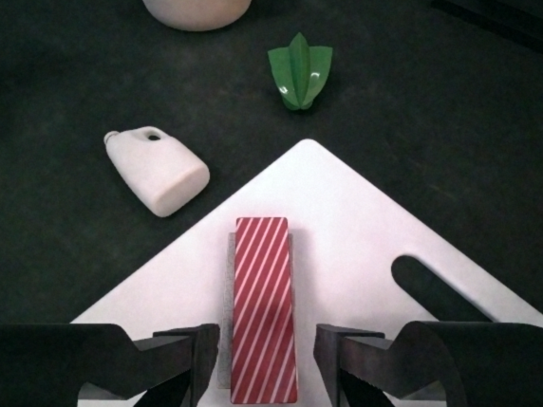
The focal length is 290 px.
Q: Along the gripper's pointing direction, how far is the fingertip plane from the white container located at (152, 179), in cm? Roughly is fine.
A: 4 cm
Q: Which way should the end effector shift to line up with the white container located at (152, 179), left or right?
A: left
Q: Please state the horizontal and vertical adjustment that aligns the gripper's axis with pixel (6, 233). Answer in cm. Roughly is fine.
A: 16 cm left; 4 cm up
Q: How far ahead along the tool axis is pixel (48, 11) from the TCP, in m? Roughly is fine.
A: 0.14 m
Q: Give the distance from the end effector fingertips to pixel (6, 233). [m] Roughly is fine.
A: 0.17 m
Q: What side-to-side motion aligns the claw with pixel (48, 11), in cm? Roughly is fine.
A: 21 cm left
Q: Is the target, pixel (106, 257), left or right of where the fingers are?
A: left
